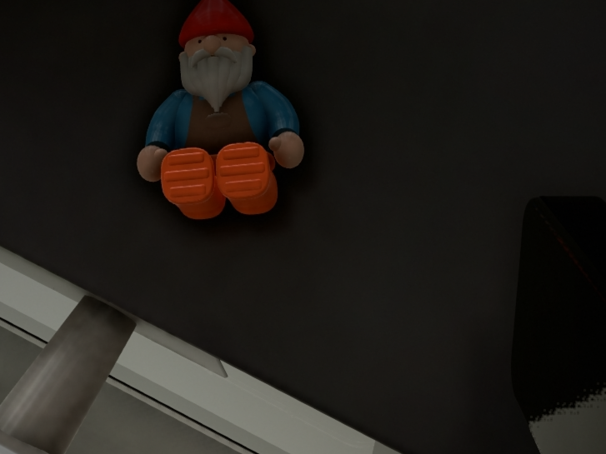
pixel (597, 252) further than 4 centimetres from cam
yes
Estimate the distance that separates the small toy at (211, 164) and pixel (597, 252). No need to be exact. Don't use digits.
eight centimetres
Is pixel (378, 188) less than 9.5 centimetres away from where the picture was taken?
no
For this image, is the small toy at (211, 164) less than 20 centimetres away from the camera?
yes
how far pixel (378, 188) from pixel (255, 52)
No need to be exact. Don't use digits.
three centimetres
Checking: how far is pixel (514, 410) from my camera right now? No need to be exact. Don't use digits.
seventeen centimetres
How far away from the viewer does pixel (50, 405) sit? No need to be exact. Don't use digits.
eighteen centimetres
